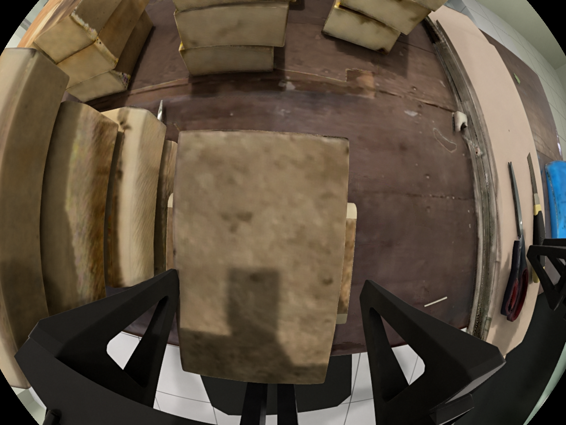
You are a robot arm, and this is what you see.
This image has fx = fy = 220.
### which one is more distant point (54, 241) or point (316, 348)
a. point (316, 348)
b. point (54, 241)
a

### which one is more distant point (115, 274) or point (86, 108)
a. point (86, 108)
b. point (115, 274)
b

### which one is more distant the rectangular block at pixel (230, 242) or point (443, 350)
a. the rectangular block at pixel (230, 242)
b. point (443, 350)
a

